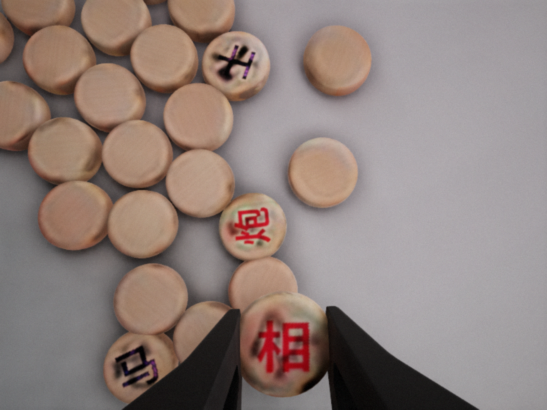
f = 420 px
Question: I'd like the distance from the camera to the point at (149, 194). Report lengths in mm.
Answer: 159 millimetres

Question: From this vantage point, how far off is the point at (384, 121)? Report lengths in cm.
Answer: 17.4 centimetres

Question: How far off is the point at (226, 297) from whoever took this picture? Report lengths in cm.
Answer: 16.5 centimetres

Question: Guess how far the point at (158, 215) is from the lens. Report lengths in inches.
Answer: 6.2 inches

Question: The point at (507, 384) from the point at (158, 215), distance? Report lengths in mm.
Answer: 150 millimetres

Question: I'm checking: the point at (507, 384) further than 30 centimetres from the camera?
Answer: no

